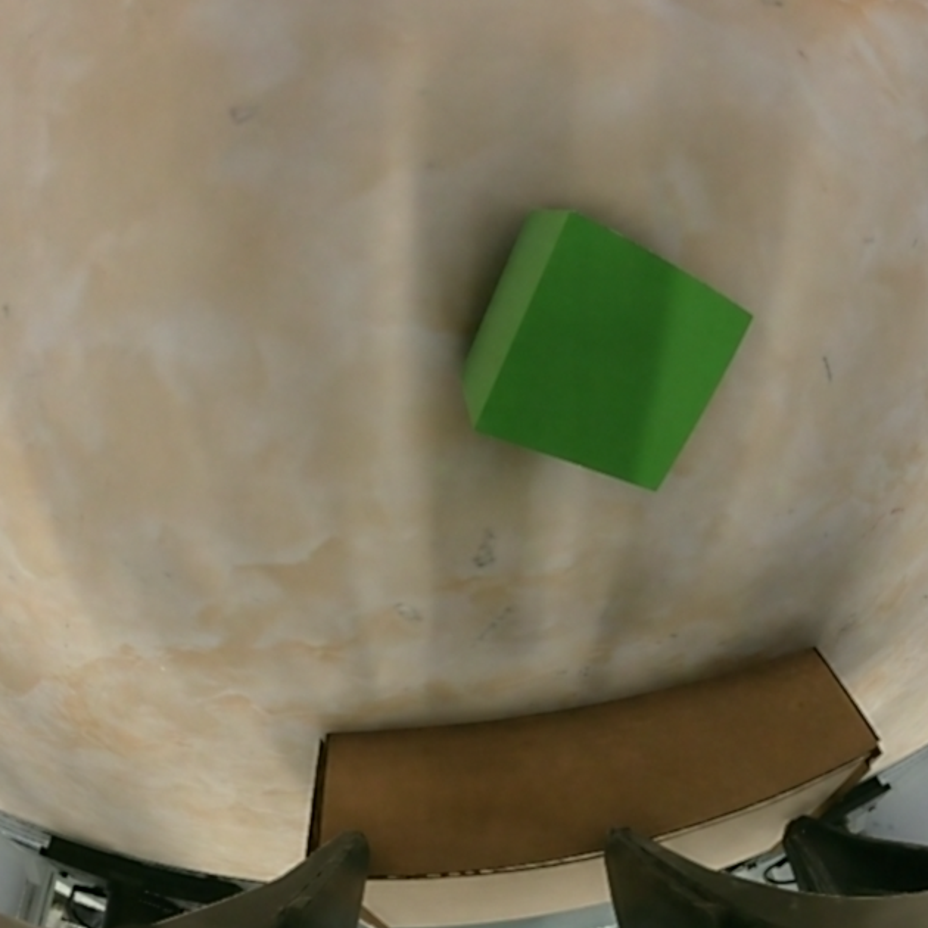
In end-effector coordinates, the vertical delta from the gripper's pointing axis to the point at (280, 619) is 1.6 inches up.
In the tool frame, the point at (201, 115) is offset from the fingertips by 1.9 inches to the left, 5.8 inches up and 0.3 inches forward.
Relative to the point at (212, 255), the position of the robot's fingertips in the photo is lower.
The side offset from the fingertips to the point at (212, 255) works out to 1.9 inches to the left.
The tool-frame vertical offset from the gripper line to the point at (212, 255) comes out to 4.8 inches up.
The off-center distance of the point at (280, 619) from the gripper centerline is 2.0 inches to the left.
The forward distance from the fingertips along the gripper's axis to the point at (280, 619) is 1.3 inches.
